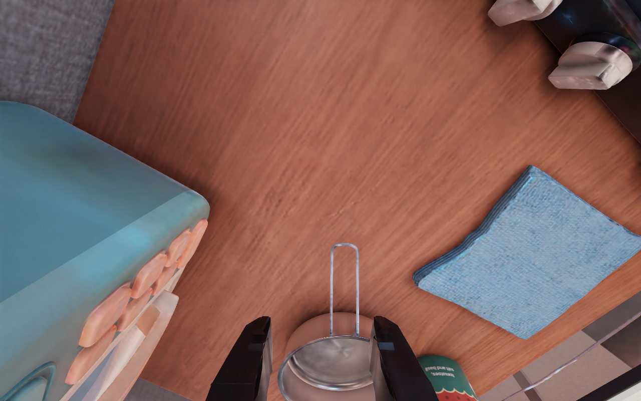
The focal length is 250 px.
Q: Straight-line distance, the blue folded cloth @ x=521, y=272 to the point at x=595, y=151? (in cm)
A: 8.9 centimeters.
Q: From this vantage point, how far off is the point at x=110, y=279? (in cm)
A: 8.0 centimeters.
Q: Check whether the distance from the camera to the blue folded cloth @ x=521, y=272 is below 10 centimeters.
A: Nope.
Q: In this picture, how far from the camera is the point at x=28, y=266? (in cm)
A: 6.7 centimeters.
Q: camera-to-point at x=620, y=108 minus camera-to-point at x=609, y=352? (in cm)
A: -106.7 centimeters.
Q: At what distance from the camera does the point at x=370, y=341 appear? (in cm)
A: 12.1 centimeters.
